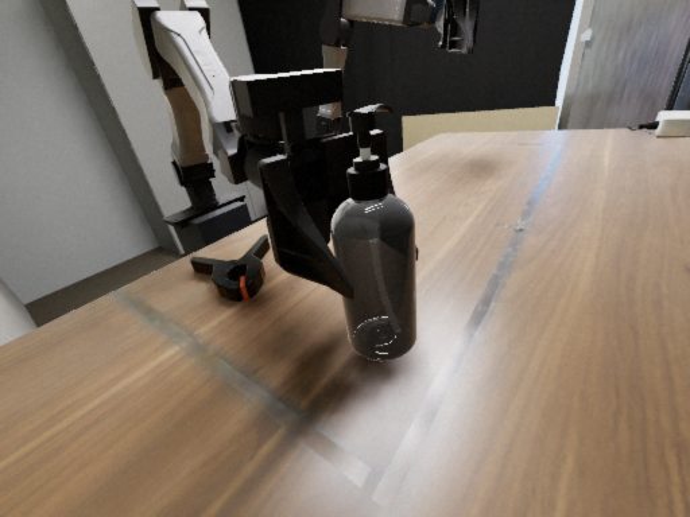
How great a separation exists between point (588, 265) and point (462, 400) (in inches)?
10.25

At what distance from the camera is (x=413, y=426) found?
225 millimetres

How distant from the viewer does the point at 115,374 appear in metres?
0.310

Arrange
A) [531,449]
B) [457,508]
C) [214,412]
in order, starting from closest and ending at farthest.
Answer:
[457,508] < [531,449] < [214,412]

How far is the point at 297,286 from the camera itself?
409mm

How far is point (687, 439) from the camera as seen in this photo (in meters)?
0.195

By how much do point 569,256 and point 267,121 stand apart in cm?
39.8

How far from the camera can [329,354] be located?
0.972 ft

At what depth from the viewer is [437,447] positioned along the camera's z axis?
0.210 m

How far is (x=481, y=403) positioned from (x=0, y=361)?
20.57 inches

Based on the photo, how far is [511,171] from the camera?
715 mm

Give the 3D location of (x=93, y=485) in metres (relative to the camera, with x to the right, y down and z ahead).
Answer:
(-0.182, 0.164, 0.218)

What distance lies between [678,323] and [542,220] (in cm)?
24.1

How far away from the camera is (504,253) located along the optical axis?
0.412 metres

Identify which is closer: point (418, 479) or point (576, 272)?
point (418, 479)

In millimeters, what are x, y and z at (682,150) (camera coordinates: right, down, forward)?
(774, -249, 691)

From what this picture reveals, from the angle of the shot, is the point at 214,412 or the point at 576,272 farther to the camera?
the point at 576,272
